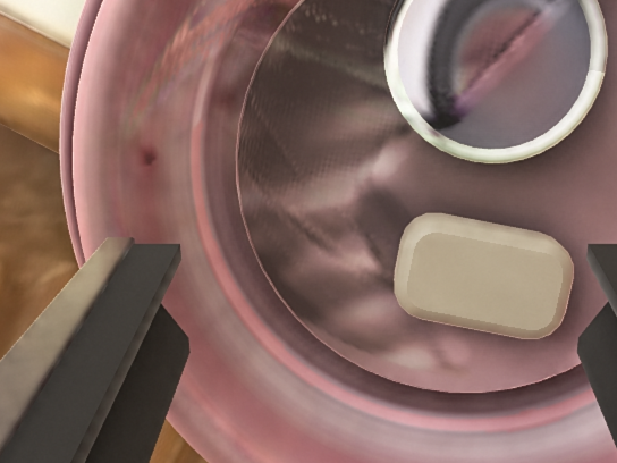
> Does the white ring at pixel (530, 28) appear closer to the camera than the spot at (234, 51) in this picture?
Yes.
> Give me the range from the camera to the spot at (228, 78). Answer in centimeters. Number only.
22.5
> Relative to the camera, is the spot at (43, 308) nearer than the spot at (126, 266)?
No.
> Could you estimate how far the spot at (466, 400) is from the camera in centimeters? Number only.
23.0
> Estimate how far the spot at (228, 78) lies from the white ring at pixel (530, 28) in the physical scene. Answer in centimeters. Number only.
7.8
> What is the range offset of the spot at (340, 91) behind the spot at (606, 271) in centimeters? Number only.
7.8
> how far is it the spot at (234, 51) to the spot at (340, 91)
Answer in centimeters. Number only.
3.3
